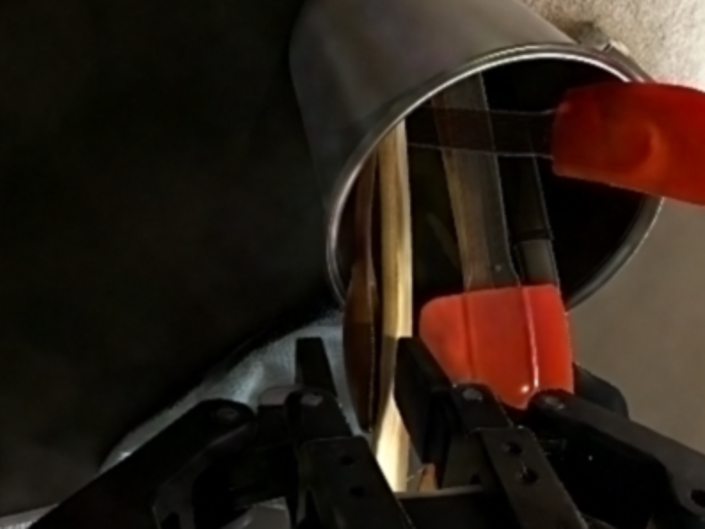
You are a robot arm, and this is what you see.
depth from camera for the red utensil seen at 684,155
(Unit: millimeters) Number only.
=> 159
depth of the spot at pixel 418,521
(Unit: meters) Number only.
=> 0.089
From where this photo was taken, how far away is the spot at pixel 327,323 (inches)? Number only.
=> 17.0
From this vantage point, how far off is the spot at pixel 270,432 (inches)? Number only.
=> 4.7
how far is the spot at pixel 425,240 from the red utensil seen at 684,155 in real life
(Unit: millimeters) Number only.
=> 158
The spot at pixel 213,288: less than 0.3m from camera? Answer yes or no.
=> no
